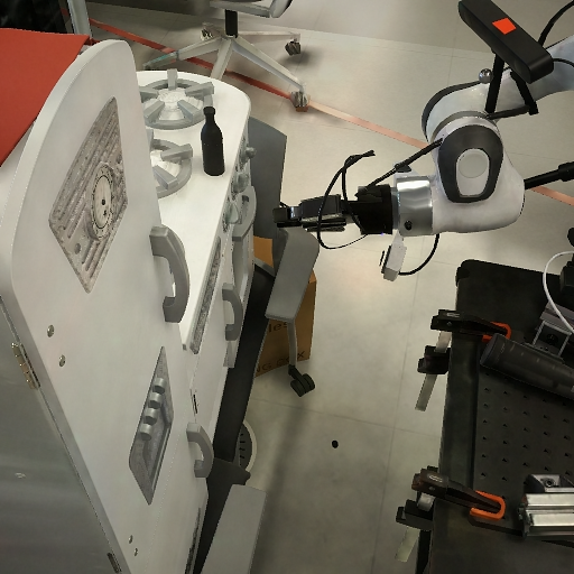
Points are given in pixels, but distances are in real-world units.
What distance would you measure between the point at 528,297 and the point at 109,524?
2.378 ft

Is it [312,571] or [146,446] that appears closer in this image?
[146,446]

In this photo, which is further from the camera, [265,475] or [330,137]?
[330,137]

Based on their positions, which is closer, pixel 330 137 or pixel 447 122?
pixel 447 122

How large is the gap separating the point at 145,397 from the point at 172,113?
593 mm

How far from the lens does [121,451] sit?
0.628 meters

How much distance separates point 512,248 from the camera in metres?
2.205

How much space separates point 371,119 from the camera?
2654 millimetres

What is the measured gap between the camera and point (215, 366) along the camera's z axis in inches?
42.75

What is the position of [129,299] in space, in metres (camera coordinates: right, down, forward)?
(-0.135, 0.011, 0.610)

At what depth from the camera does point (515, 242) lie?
7.290 feet

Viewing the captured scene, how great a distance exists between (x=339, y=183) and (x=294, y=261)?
3.905ft

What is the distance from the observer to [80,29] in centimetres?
111.1

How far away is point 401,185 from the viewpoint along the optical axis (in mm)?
1018

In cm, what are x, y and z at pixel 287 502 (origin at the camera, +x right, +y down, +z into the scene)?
(0.1, 49.7, 164.2)

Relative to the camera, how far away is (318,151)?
2520mm

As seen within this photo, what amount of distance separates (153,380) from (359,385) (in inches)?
47.49

